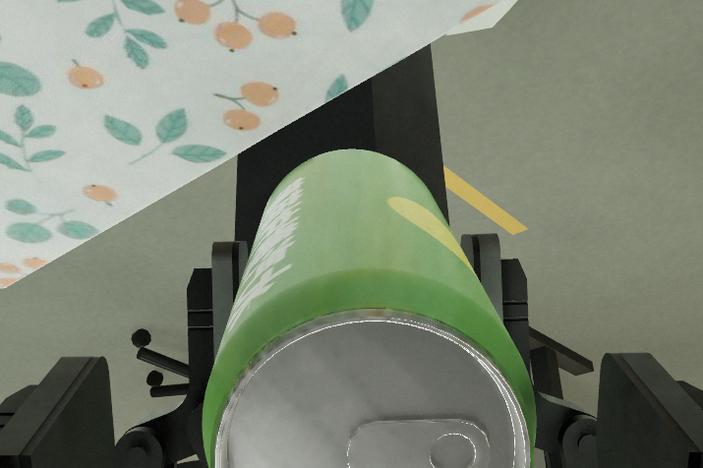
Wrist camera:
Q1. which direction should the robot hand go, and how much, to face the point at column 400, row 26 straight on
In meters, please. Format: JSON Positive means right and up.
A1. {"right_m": 0.03, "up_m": 0.06}

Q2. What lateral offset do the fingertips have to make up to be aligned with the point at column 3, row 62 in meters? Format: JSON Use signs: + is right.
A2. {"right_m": -0.19}

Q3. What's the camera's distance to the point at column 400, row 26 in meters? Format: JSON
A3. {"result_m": 0.47}

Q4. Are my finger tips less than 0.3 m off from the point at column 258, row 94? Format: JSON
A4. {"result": false}

